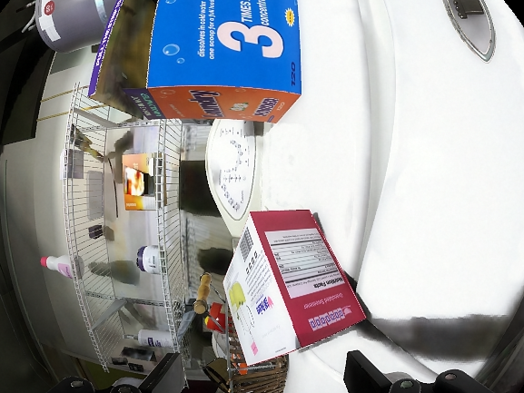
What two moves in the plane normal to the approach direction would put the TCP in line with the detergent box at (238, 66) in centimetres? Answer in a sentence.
Move 3 cm to the left and 29 cm up.
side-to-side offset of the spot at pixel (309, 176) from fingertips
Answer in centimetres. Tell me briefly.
Something like 6 cm to the right.
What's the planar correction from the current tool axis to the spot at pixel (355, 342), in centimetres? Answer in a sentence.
Aligning the claw with the spot at pixel (355, 342) in the gripper's own frame takes 9 cm to the right and 3 cm down.
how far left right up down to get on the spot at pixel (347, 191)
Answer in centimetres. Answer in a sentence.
Slide 7 cm to the right and 11 cm up.
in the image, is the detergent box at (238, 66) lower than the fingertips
No.
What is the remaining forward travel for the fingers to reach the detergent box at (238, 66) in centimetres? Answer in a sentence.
It's 11 cm.
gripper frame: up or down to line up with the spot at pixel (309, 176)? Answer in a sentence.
In the gripper's own frame, pointing straight at the spot at pixel (309, 176) requires the gripper to move up.
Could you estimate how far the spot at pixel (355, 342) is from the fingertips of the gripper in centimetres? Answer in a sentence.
Distance is 12 cm.
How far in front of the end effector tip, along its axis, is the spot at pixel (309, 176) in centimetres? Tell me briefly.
Roughly 13 cm.
